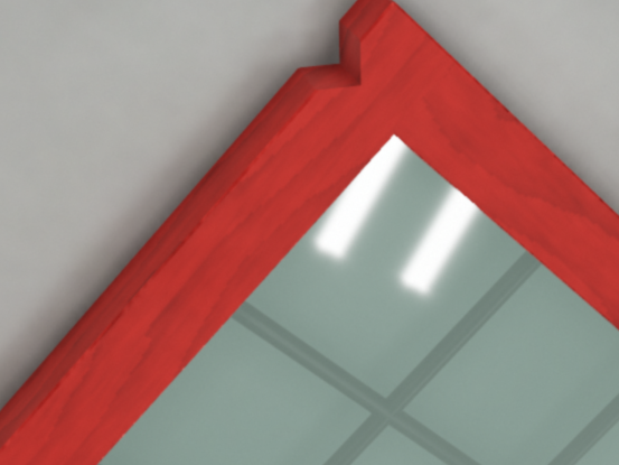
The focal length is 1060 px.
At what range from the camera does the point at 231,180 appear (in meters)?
0.131

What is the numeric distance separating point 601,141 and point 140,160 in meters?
0.066

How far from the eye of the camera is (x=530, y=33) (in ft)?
0.467

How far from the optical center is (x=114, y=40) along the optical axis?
130 mm

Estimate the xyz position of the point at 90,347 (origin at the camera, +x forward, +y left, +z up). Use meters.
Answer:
(0.134, 0.028, -0.015)

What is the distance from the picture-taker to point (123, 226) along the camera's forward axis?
0.140 meters

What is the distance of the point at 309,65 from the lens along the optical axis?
0.449ft

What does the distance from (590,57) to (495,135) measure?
22mm

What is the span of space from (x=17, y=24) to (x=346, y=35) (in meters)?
0.040

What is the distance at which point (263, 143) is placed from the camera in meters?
0.130

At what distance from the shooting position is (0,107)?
13.0 centimetres

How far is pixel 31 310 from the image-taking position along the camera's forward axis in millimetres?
142

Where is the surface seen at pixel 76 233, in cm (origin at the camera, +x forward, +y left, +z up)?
(13.9, 3.0, 0.0)

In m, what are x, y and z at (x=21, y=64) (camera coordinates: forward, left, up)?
(0.128, 0.035, 0.020)

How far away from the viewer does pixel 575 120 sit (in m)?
0.149
